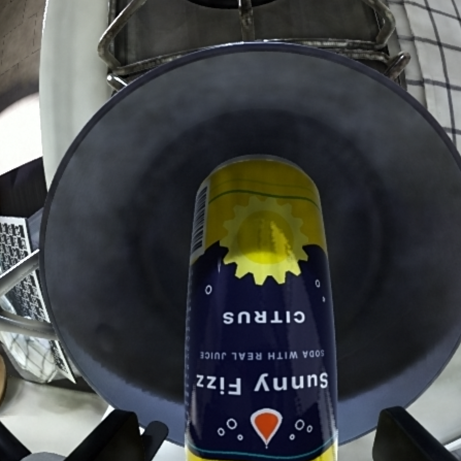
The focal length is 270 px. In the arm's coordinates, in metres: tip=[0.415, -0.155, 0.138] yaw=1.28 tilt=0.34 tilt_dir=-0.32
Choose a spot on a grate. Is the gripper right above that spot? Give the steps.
Grate: pixel (383, 29)
Going straight down, the gripper lands at: (256, 335)
Gap right in the picture ≈ 0.091 m
Gap up in the picture ≈ 0.186 m
Picture right, in the arm's axes = (cos(yaw), sin(yaw)) = (cos(1.28), sin(1.28)) = (0.287, 0.958)
Picture up, in the arm's axes = (-sin(yaw), cos(yaw)) = (-0.958, 0.287)
Move = gap right × picture right + gap up × picture up = 0.091 × (0.287, 0.958) + 0.186 × (-0.958, 0.287) = (-0.152, 0.141) m
New position = tip + move = (0.415, -0.155) + (-0.152, 0.141) = (0.263, -0.014) m
Distance to move = √((-0.152)² + 0.141²) = 0.207 m
Lined up (within 0.02 m)? 0.207 ≥ 0.02, so no
